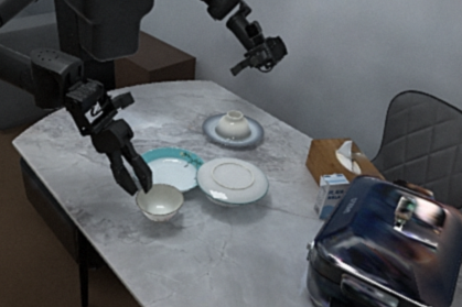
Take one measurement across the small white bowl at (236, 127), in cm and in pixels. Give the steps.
Physical size ~ 10.4 cm
Edges: (216, 125), (248, 125)
Apparent size = 248 - 216 = 32 px
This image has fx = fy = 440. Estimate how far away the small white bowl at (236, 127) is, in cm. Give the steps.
Distance = focal length * physical size / apparent size = 440 * 10.4 / 32 = 143.0 cm
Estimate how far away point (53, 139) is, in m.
1.35
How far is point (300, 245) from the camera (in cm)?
103.9
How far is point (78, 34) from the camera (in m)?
1.52
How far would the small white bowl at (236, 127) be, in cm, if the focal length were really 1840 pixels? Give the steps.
Distance = focal length * physical size / apparent size = 1840 * 10.4 / 32 = 598.0 cm
